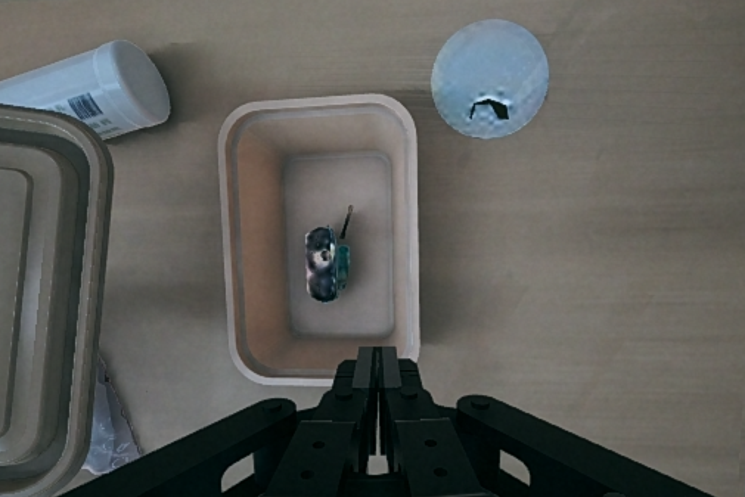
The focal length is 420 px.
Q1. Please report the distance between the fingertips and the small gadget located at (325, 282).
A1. 13.0 cm

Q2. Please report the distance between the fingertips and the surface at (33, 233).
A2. 16.8 cm

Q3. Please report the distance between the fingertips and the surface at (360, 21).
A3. 25.7 cm

